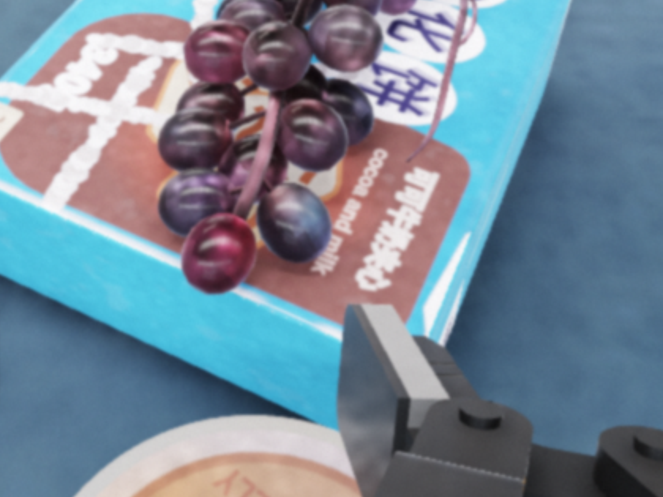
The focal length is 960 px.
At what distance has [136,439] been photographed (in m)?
0.26

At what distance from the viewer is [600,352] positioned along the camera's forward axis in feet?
0.97

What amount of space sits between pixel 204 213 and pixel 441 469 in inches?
5.65

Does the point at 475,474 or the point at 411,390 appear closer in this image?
the point at 475,474

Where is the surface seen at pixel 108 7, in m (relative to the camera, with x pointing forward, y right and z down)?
(0.286, -0.068, -0.074)

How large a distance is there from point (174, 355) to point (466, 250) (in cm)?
8.8

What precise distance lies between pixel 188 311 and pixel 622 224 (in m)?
0.16

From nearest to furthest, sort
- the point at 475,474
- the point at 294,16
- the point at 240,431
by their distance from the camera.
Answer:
the point at 475,474 < the point at 240,431 < the point at 294,16

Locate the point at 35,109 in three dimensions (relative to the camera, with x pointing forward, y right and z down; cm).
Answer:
(25.6, -8.1, -3.8)

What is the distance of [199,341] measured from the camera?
25.7 cm

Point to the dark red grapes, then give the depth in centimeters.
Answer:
(231,46), 24.2 centimeters

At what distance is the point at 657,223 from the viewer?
1.087 ft

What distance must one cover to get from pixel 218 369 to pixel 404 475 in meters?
0.18

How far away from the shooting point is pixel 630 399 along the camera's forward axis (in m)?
0.29

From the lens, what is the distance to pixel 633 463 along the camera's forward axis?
108 mm

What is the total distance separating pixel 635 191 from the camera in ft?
1.11

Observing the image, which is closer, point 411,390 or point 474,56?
point 411,390

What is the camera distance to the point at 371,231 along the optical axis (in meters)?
0.25
